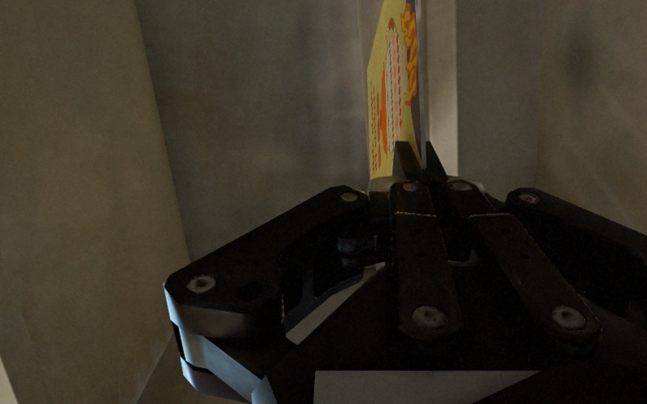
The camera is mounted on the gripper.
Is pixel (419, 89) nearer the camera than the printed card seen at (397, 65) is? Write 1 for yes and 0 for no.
1
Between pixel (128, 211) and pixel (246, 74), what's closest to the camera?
Pixel (128, 211) is in front.
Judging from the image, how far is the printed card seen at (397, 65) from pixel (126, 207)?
Best guess: 441 millimetres.
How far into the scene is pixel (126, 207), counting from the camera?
Estimated at 539 millimetres.
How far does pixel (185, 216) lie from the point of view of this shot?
The depth is 721 millimetres.
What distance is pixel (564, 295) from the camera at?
80 millimetres or so.
